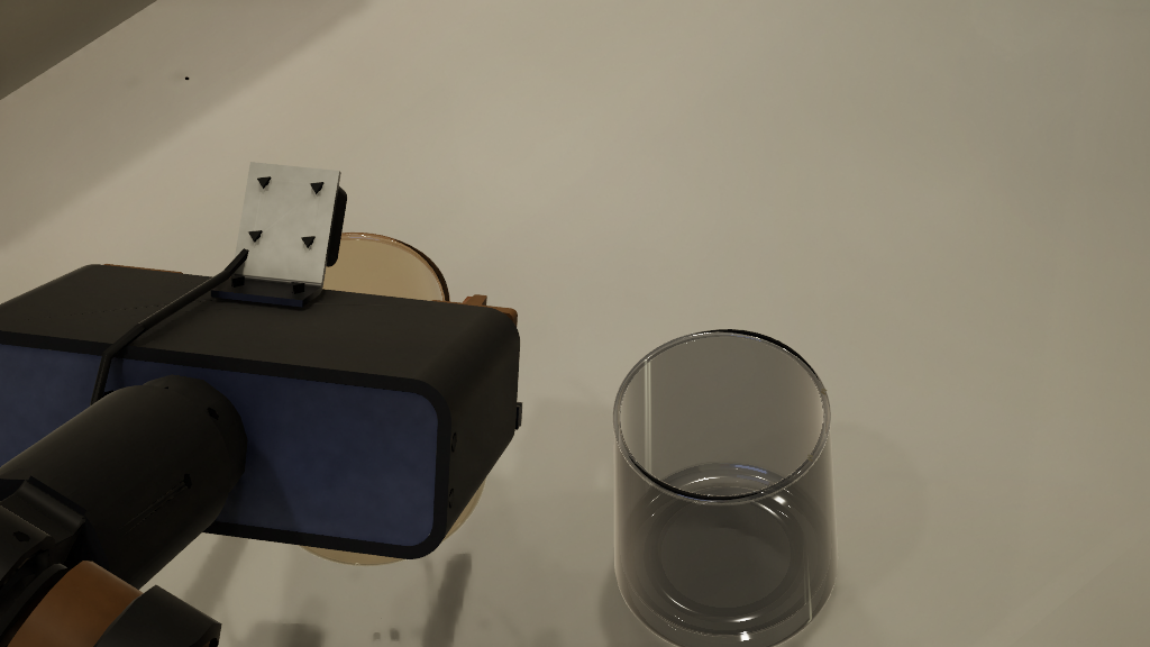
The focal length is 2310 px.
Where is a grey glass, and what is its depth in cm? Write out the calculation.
Position in the image: (713, 454)
Opposite edges: (614, 489), (834, 487)
Apparent size = sqrt((834 - 614)**2 + (489 - 487)**2) = 220 px
Physical size ~ 7.2 cm
Distance = focal length * physical size / apparent size = 2310 * 7.2 / 220 = 75.6 cm
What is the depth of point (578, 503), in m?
0.83
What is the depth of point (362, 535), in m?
0.60
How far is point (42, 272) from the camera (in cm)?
92.7
